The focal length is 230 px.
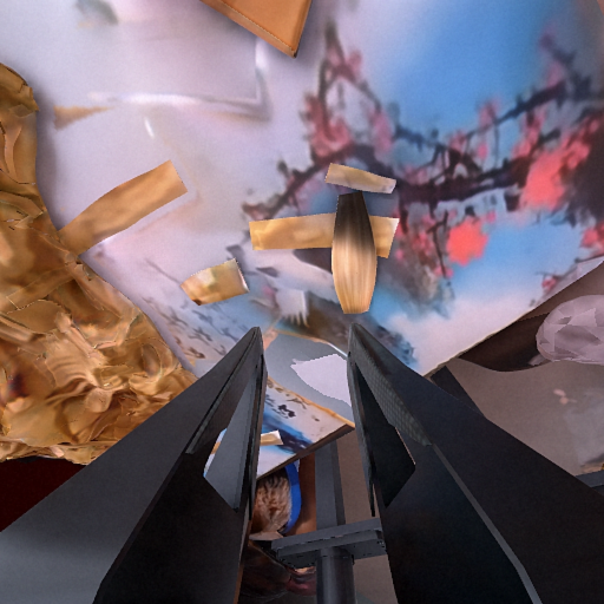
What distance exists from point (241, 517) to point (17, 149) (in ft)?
0.749

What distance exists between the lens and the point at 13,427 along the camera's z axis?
0.576 ft

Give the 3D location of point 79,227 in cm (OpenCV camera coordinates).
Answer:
(-16.1, -5.4, 16.3)

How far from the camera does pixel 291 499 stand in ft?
2.547

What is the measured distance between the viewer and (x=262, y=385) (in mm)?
90

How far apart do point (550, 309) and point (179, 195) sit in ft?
1.062

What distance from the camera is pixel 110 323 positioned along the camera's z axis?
0.181 metres

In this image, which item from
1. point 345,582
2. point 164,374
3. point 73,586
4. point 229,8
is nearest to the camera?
point 73,586

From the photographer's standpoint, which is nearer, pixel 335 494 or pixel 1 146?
pixel 1 146

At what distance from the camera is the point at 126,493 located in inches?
1.34

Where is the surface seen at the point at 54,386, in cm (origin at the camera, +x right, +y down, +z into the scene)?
(-21.1, 7.2, 19.2)

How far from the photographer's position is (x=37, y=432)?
0.618 ft

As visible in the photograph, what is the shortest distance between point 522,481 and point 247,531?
841 mm

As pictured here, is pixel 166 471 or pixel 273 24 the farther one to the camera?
pixel 273 24

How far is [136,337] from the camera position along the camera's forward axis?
0.193 meters

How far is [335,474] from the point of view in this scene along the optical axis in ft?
1.594

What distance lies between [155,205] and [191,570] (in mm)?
183

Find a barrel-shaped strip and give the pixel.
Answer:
[362, 269]

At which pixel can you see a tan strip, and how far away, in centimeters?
[146, 194], 15.3 centimeters
